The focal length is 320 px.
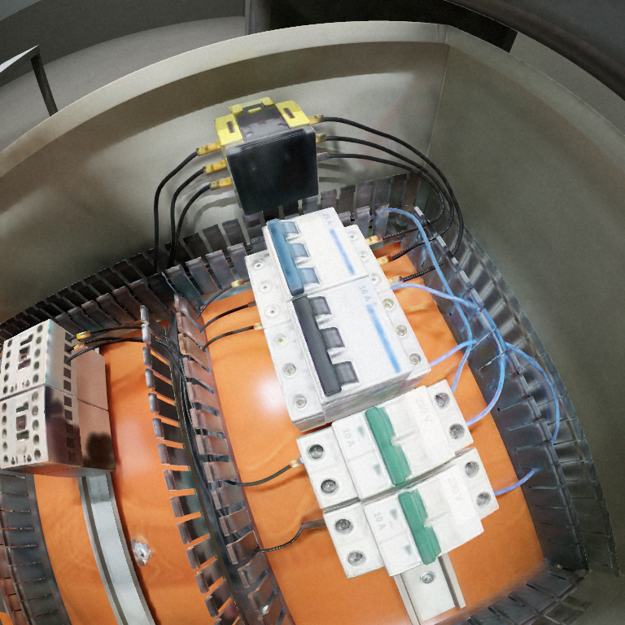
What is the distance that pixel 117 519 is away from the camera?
15.5 centimetres

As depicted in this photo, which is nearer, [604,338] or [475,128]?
[604,338]

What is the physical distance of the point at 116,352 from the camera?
0.222 meters

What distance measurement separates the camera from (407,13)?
54.8 cm

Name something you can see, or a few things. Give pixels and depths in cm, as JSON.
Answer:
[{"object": "green breaker toggle", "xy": [417, 510], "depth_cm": 10.3}, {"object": "rotary switch", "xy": [261, 150], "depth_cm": 14.1}, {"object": "black breaker toggle", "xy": [321, 348], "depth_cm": 13.6}, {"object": "blue breaker toggle", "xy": [302, 281], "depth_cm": 15.5}]

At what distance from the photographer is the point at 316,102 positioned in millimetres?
181

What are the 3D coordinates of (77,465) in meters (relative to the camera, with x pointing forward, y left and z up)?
(0.134, 0.139, -0.090)

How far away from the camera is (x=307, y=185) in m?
0.171

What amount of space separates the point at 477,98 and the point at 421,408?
203 mm

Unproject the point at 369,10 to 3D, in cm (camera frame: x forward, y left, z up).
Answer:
(53.0, -14.6, 77.0)

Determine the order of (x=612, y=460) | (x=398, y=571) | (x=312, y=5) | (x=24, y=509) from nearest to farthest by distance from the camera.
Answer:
(x=398, y=571), (x=612, y=460), (x=24, y=509), (x=312, y=5)

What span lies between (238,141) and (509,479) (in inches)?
10.27

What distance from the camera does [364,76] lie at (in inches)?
6.72

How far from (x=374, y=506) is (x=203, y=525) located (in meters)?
0.111

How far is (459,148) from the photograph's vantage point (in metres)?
0.205

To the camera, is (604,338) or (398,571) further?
(604,338)

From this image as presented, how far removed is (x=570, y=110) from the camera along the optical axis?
8.5 centimetres

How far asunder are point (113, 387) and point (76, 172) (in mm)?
161
